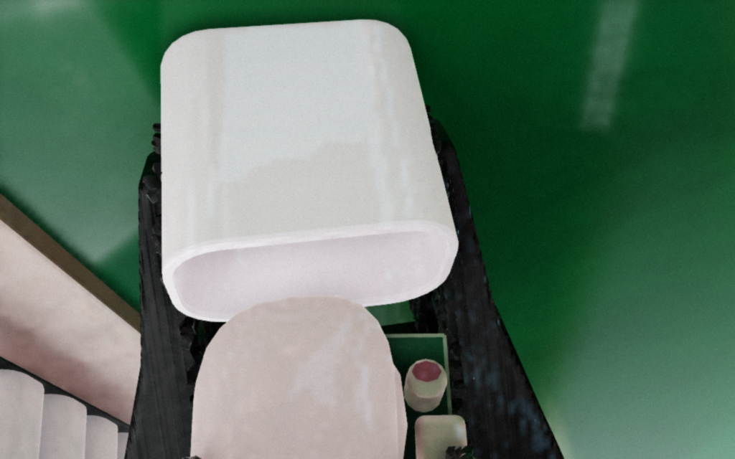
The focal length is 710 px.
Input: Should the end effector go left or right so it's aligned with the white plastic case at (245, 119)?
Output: left
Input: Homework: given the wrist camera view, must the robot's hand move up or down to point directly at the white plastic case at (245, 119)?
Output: up
